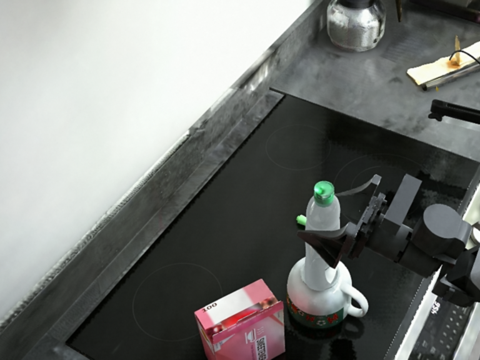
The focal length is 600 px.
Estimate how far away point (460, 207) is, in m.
1.280
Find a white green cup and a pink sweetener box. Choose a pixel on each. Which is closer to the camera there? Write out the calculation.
White green cup: pixel (311, 304), depth ≈ 104.6 cm
Pink sweetener box: pixel (255, 317), depth ≈ 92.4 cm
Compare the depths: 92.4 < 104.6
Closer: pink sweetener box
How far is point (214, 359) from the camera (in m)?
0.963
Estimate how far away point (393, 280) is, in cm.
116.0
